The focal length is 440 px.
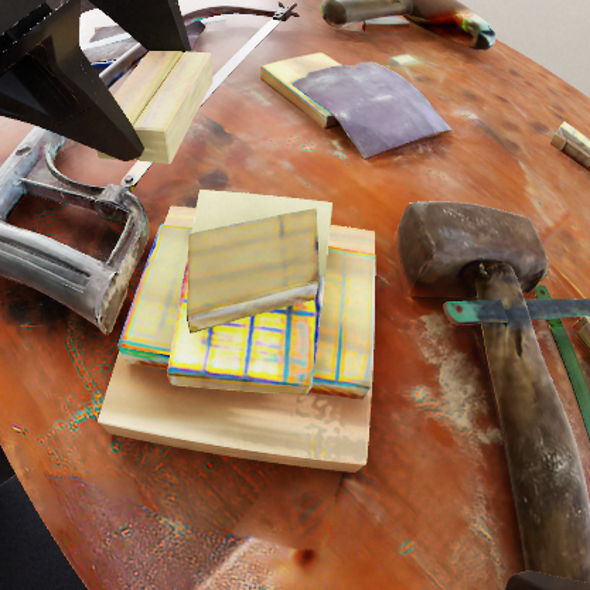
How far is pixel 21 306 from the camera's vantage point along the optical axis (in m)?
0.226

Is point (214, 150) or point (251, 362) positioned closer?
point (251, 362)

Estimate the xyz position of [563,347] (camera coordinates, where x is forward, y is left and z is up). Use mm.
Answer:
(251, -175, -30)

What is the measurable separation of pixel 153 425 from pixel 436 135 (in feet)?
1.062

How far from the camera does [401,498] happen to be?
19.3 cm

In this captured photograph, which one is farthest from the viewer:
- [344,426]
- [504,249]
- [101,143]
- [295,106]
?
[295,106]

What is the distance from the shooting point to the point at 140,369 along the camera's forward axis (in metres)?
0.194

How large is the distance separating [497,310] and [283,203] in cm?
12.3

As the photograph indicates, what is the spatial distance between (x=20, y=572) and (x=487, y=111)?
0.781 m

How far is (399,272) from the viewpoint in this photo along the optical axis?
268 mm

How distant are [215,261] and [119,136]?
65 millimetres

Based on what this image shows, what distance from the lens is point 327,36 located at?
0.455m

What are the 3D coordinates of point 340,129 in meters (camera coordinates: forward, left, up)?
(0.345, -0.039, 0.135)

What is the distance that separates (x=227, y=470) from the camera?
0.631 feet

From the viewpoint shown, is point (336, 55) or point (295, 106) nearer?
point (295, 106)

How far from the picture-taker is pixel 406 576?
0.565ft

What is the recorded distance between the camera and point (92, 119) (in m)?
0.143
